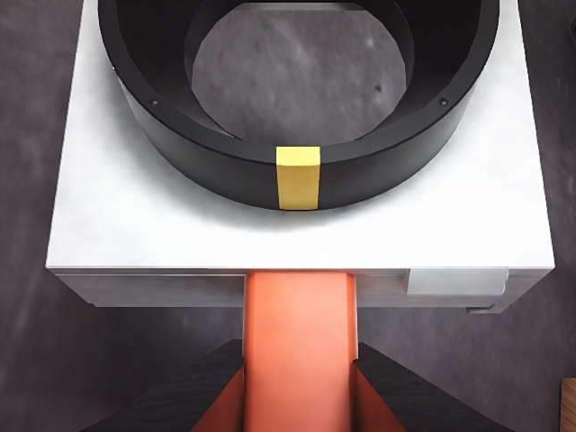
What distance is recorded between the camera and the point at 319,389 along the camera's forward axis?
10.1 cm

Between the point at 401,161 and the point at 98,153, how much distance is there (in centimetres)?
5.0

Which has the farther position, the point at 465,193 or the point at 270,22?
the point at 270,22

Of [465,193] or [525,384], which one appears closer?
[465,193]

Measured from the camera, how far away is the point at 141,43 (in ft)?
0.354

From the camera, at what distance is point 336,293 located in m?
0.107

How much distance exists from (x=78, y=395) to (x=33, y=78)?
8.2cm

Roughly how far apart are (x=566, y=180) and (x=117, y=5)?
0.333 m

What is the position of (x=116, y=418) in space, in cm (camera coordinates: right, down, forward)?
(-2.0, 2.3, 7.9)

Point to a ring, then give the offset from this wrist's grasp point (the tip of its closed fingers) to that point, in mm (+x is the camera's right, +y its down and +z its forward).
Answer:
[447, 43], offset (24, -52, -8)

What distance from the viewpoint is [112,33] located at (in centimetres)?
10.2

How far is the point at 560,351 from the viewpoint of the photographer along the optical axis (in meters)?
0.337

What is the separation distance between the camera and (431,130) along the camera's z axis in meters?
0.097

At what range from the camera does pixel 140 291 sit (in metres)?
0.120

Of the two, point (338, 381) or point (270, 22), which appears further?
point (270, 22)

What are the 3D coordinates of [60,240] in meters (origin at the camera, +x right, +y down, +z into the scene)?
(-0.036, 0.004, 0.109)

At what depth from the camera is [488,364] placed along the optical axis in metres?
0.292

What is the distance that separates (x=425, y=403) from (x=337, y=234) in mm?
33
